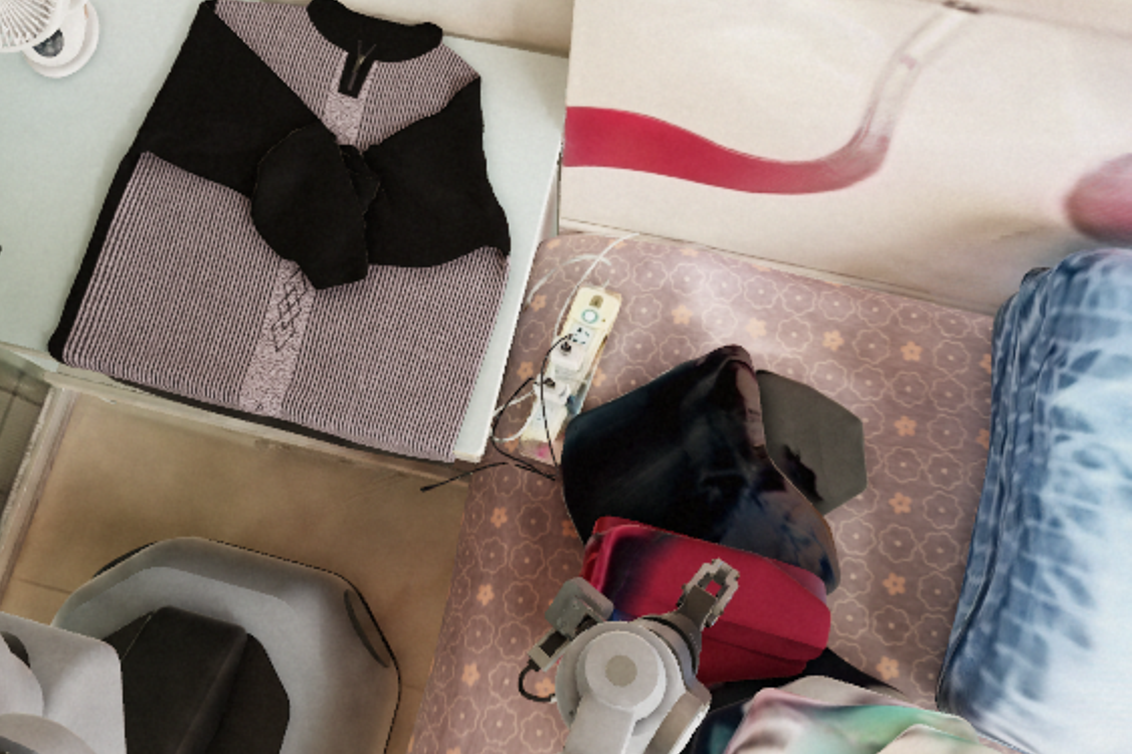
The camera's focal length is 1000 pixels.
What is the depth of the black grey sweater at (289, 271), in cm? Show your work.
Physical span ≈ 51.9 cm
Edges: (245, 420), (366, 16)
Span in the image = √((366 − 245)² + (420 − 16)²) = 422 px
Distance = focal length × physical span / span in the image = 1000 × 51.9 / 422 = 123.0 cm
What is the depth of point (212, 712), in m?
1.349
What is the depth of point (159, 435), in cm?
182.9
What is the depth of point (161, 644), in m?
1.348
